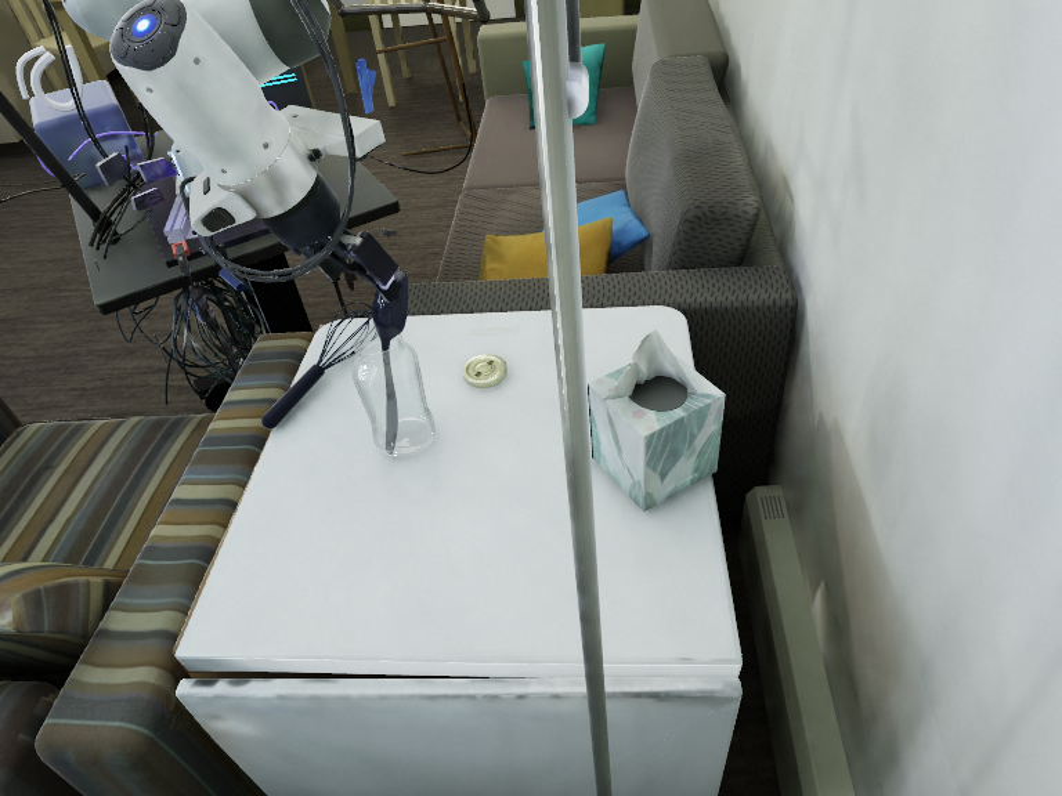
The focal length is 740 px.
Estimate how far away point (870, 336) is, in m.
0.947
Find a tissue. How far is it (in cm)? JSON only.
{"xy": [656, 357], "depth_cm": 83.0}
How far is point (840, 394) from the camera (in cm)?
108.1
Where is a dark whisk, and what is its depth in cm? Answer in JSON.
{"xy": [292, 397], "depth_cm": 106.6}
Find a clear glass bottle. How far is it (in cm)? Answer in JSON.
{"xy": [393, 371], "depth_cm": 89.6}
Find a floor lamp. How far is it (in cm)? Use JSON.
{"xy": [557, 79], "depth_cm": 26.6}
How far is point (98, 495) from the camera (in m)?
1.319
